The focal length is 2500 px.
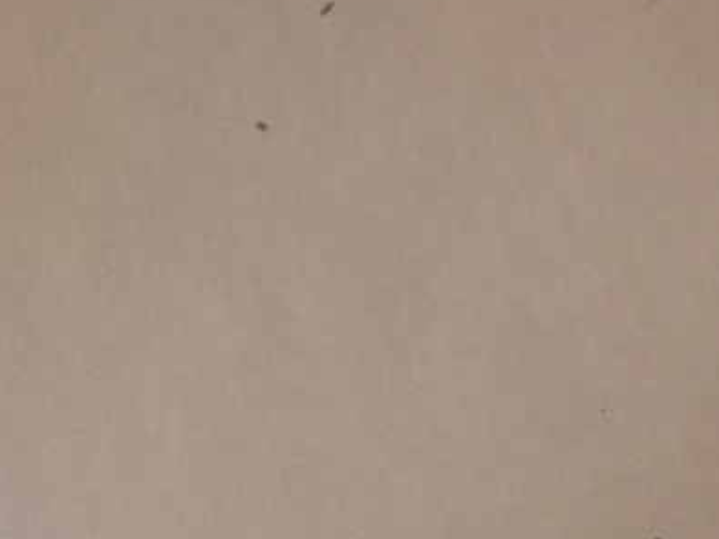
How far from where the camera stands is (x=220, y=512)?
542 millimetres

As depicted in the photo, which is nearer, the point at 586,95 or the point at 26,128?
the point at 586,95

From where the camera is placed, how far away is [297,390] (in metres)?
0.505

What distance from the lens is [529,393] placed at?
443 mm

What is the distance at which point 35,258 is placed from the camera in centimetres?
58.4

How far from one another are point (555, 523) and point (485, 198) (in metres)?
0.059

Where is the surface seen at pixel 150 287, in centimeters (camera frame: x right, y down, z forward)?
(-4.5, 0.4, 54.3)

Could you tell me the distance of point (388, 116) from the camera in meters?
0.457

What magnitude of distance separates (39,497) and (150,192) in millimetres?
112

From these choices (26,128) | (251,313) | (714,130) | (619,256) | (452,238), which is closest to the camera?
(714,130)

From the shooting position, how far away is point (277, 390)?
51.1cm

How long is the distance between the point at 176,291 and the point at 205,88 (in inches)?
2.01

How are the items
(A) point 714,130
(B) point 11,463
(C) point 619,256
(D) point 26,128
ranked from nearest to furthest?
(A) point 714,130, (C) point 619,256, (D) point 26,128, (B) point 11,463

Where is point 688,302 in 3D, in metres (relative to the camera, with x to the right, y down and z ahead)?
(0.053, 0.005, 0.403)

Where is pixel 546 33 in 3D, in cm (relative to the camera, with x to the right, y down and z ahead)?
(3.1, -3.9, 41.6)

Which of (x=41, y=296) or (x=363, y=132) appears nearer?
(x=363, y=132)

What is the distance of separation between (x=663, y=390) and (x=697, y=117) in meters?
0.049

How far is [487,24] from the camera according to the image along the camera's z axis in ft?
1.403

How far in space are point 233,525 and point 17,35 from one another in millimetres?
123

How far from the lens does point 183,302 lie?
53.3 cm

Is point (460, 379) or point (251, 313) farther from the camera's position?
point (251, 313)

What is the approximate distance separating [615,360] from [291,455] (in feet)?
0.360

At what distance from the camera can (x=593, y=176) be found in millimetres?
415
